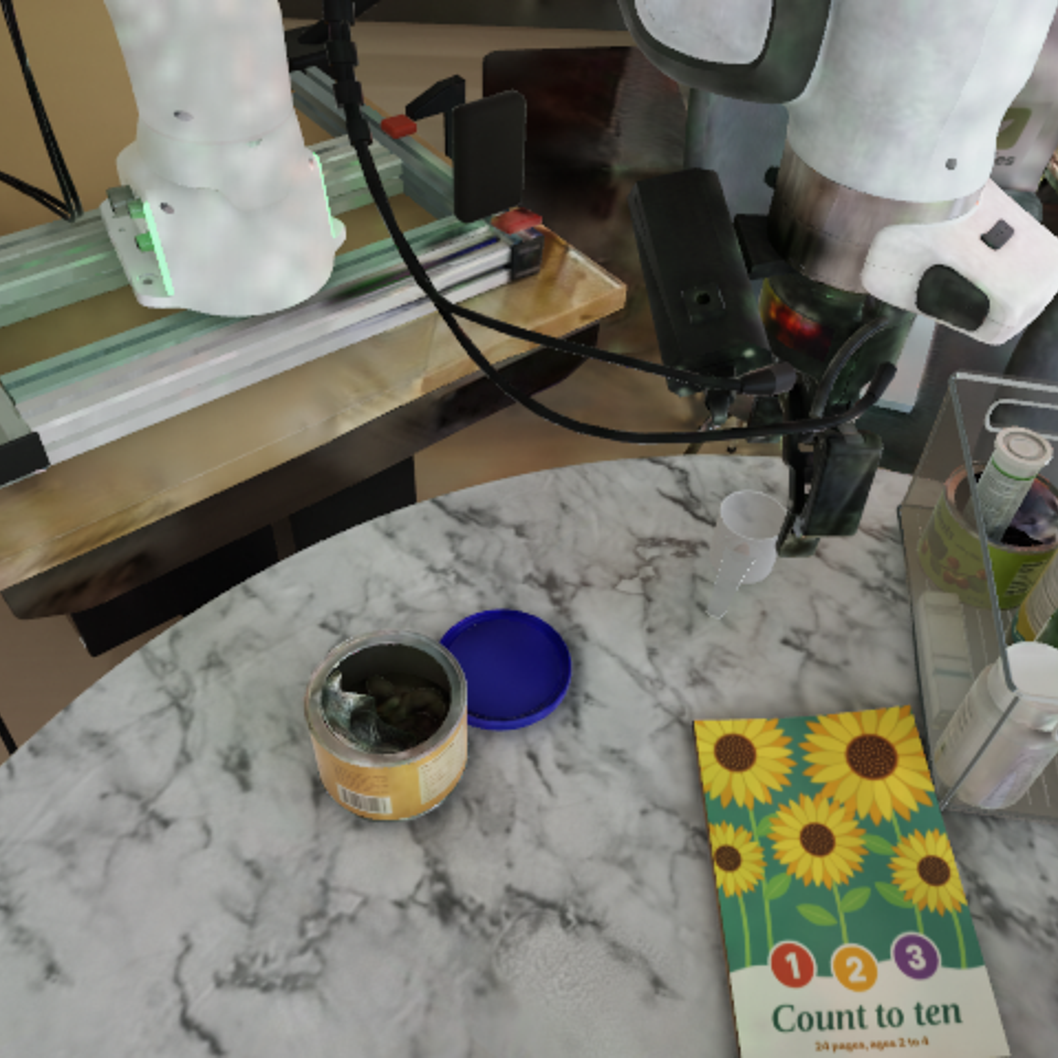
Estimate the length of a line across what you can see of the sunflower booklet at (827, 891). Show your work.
Physical size ≈ 13.1 cm
Edge pixels: (716, 907), (958, 873)
Apparent size = √((958 - 716)² + (907 - 873)²) = 244 px
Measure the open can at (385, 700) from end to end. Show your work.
Physical size ≈ 10.4 cm
Edge pixels: (383, 630), (389, 822)
Apparent size = √((389 - 383)² + (822 - 630)²) = 192 px
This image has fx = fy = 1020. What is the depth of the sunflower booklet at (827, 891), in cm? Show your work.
Depth = focal length × physical size / apparent size = 1020 × 13.1 / 244 = 54.8 cm
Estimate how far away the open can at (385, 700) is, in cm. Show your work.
Depth = focal length × physical size / apparent size = 1020 × 10.4 / 192 = 55.2 cm
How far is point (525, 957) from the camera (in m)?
0.518
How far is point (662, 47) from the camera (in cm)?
42.1
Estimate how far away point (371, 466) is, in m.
0.888
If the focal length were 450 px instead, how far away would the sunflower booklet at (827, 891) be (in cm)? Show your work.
Depth = focal length × physical size / apparent size = 450 × 13.1 / 244 = 24.2 cm
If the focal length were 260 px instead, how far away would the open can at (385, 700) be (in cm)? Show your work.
Depth = focal length × physical size / apparent size = 260 × 10.4 / 192 = 14.1 cm
